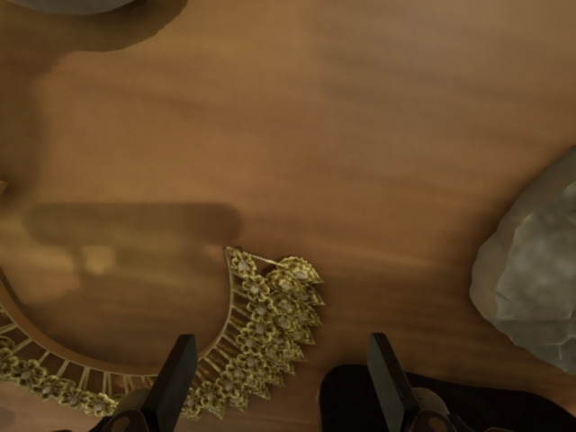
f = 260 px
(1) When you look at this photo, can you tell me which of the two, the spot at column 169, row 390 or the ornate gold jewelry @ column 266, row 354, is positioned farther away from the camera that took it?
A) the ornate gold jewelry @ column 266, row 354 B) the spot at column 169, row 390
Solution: A
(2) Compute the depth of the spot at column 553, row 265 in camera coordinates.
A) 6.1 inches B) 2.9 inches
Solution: A
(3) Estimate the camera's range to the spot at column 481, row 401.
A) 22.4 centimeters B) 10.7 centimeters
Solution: A
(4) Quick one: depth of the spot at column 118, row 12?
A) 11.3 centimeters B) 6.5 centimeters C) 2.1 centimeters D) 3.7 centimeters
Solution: A
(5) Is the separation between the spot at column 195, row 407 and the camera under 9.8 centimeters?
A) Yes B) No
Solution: B
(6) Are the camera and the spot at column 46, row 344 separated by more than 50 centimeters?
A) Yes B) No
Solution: B
